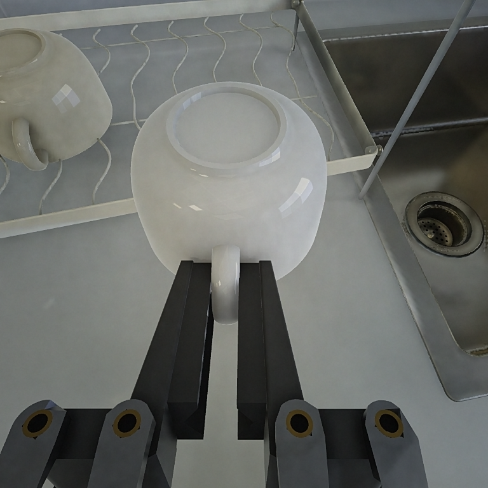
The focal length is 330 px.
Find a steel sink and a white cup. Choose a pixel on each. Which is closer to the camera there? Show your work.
Steel sink: pixel (454, 370), depth ≈ 22.9 cm
White cup: pixel (248, 162), depth ≈ 11.1 cm
Compare the depths: 11.1 < 22.9
Closer to the camera: white cup
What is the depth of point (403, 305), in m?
0.25
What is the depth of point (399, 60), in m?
0.45
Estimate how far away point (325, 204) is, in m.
0.29
